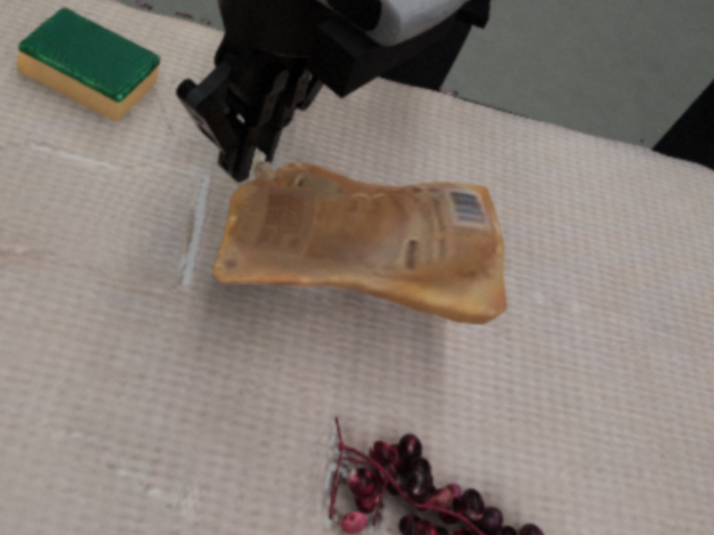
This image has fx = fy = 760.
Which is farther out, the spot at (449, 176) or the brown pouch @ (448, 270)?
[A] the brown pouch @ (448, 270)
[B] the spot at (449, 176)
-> [B] the spot at (449, 176)
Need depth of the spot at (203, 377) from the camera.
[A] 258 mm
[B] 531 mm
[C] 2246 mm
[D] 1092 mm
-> [B] 531 mm
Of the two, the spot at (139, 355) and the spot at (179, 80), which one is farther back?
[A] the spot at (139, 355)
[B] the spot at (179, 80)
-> [B] the spot at (179, 80)
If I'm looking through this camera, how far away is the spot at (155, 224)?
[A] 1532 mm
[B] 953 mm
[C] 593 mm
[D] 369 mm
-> [C] 593 mm
